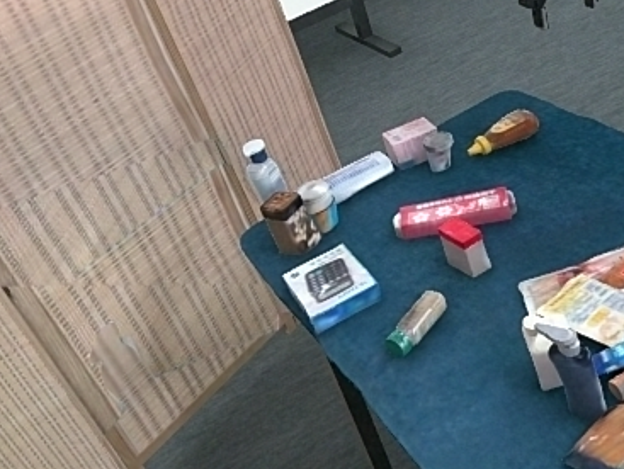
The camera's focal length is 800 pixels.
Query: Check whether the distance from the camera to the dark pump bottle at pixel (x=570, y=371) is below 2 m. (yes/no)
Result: yes
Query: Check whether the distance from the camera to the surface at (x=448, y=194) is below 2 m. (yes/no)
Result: yes
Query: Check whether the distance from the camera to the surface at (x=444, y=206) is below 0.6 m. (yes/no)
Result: no
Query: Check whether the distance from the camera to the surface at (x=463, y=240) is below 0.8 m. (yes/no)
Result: no
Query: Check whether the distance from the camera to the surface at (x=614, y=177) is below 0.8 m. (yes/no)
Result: no
